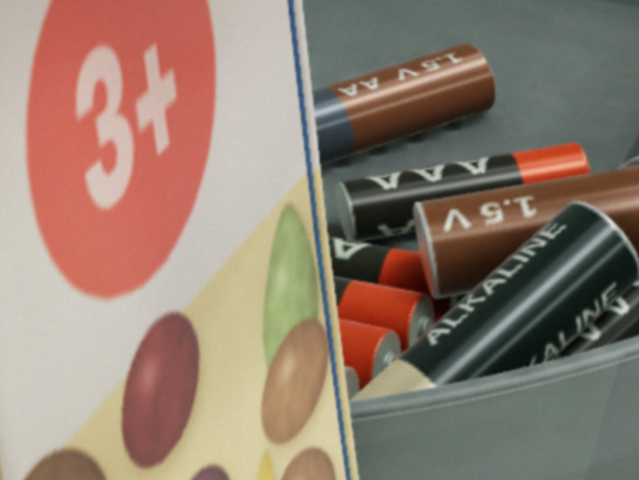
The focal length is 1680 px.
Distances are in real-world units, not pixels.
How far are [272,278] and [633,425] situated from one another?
0.085m

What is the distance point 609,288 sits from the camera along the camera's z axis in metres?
0.230

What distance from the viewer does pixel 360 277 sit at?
26.2cm

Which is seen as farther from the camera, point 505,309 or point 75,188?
point 505,309

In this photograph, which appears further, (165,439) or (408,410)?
(408,410)

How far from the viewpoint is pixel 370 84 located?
312mm

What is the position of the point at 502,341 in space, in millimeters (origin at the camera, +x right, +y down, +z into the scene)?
(24, 14, 223)

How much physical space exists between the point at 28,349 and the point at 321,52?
0.262m

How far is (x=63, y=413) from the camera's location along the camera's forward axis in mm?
109

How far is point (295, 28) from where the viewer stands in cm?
13.3

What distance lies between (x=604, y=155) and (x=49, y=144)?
0.216 m

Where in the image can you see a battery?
[442, 87]

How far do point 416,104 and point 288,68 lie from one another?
0.181 metres

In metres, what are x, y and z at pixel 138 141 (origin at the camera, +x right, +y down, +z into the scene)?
(-0.012, -0.007, 0.113)

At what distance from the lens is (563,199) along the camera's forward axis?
0.804 feet

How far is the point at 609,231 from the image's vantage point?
0.755ft

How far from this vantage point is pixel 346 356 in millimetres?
242

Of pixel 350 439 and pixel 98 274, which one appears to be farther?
pixel 350 439
